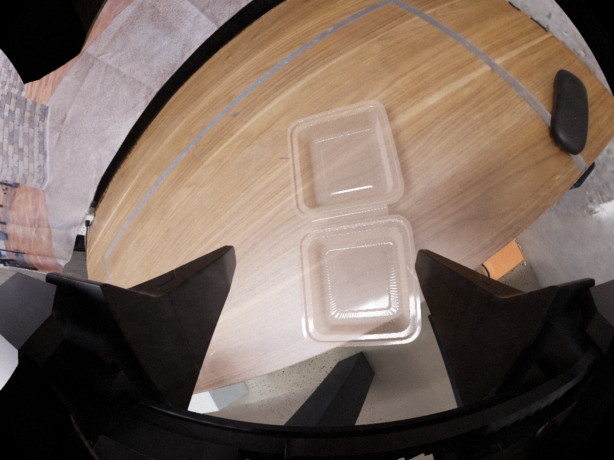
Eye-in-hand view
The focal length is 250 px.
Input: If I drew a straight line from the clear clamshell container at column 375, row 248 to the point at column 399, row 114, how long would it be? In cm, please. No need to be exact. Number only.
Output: 19
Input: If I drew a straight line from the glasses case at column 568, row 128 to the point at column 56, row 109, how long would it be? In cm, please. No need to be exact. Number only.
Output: 99
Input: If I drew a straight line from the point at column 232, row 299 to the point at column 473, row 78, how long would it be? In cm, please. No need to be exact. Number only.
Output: 52
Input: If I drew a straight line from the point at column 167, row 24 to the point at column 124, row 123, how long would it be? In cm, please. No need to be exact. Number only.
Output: 29
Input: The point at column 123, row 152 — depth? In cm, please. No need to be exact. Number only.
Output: 60
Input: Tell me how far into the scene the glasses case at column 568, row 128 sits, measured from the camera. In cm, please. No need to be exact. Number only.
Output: 18
